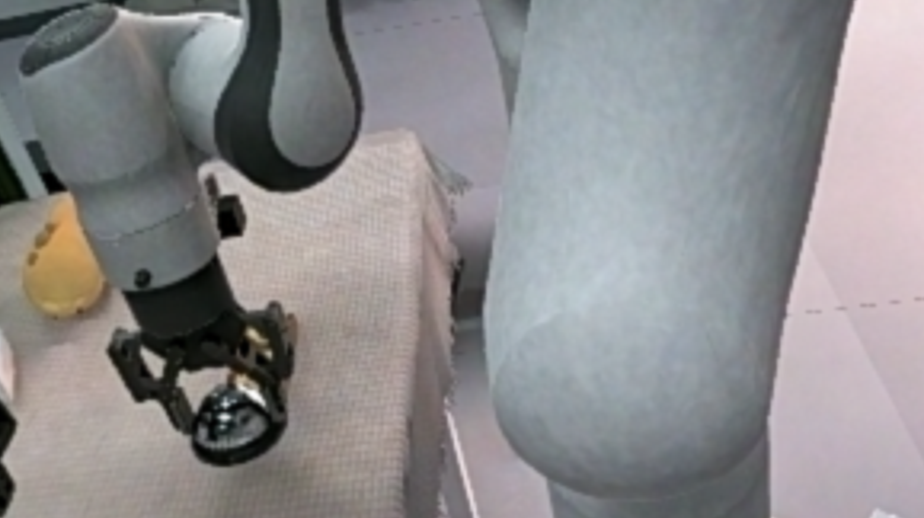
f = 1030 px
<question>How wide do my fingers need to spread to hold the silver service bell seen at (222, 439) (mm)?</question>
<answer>76 mm</answer>
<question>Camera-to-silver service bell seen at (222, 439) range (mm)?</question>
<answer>822 mm</answer>
